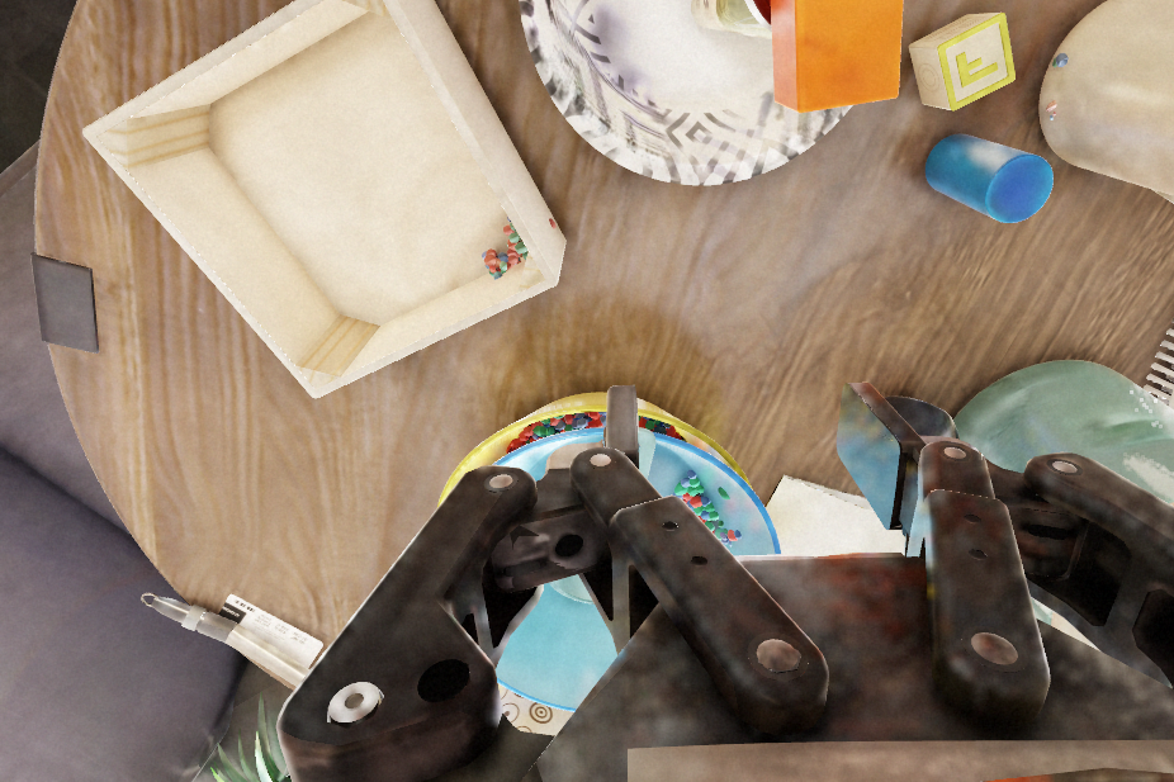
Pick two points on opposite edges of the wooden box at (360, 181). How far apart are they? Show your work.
Real size ≈ 14.0 cm
Edge pixels: (206, 275), (490, 103)
Apparent size = √((490 − 206)² + (275 − 103)²) = 332 px
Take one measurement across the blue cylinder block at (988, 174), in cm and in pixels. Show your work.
Real size ≈ 3.1 cm
Edge pixels: (977, 210), (999, 144)
Apparent size = √((999 − 977)² + (210 − 144)²) = 70 px
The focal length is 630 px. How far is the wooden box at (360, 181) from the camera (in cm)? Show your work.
Depth = focal length × real size / apparent size = 630 × 14.0 / 332 = 26.6 cm
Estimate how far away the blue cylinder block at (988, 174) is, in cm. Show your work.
Depth = focal length × real size / apparent size = 630 × 3.1 / 70 = 27.9 cm
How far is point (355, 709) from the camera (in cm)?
7.1
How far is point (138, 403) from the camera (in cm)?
36.2
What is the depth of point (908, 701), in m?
0.075
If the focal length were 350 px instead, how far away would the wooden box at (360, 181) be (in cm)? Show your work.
Depth = focal length × real size / apparent size = 350 × 14.0 / 332 = 14.8 cm
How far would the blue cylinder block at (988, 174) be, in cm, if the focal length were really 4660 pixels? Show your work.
Depth = focal length × real size / apparent size = 4660 × 3.1 / 70 = 206.4 cm
